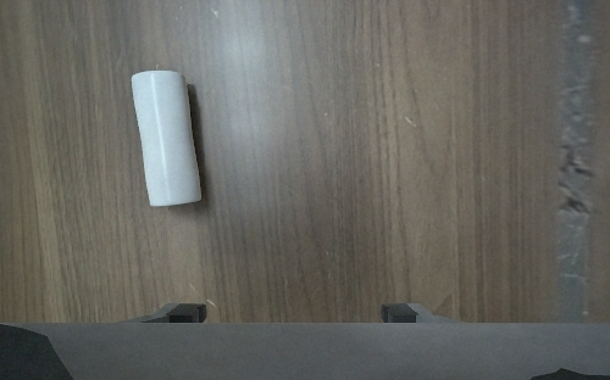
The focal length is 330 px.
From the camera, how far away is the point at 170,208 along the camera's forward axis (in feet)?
0.740

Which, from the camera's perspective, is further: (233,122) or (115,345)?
(233,122)

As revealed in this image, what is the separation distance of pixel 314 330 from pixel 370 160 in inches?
6.21

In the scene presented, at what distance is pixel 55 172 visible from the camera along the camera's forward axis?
0.738 ft

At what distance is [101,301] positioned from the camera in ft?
0.763

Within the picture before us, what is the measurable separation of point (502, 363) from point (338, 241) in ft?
0.537

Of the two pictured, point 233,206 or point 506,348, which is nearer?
point 506,348

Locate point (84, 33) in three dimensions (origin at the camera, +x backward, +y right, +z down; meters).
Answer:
(-0.216, -0.145, -0.103)

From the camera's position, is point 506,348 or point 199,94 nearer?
point 506,348

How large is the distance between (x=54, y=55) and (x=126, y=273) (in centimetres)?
15.4

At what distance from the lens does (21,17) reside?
8.52 inches

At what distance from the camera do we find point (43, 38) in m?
0.217

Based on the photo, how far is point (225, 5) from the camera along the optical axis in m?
0.213

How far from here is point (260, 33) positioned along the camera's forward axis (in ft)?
0.701

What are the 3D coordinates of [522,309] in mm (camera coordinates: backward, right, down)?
(-226, 148, 82)

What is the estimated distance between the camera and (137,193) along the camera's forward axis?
225mm

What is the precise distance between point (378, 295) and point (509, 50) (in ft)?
0.591
